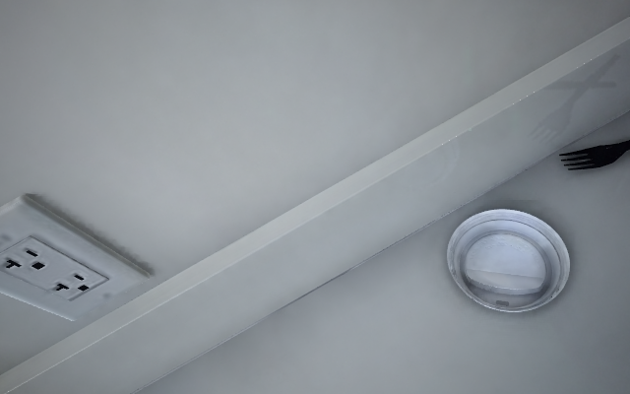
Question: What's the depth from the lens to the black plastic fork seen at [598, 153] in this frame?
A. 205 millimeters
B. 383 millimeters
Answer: B.

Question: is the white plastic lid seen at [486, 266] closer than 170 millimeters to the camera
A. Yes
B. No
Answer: B.

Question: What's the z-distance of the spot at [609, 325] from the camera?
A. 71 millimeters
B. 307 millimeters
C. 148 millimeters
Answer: B.

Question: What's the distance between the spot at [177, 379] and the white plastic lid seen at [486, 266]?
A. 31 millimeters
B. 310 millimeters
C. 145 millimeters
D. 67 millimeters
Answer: B.

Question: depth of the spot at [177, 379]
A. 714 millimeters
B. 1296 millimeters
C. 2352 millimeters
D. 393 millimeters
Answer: D.

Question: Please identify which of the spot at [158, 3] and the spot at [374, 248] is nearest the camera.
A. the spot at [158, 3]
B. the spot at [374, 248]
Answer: A.

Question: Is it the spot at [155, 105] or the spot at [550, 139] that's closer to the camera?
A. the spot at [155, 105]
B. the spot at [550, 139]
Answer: A.

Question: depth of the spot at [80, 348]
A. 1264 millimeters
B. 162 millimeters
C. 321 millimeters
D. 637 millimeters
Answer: C.

